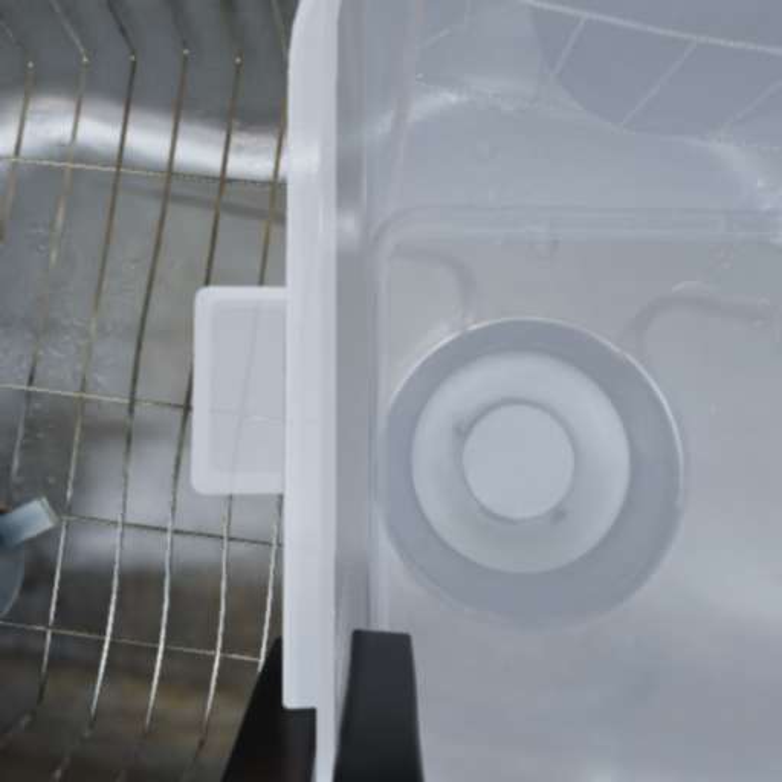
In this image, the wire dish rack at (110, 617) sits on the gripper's left.
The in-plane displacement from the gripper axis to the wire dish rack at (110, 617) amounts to 4.8 inches left and 3.2 inches down.
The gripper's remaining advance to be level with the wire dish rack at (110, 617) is 7.7 inches.
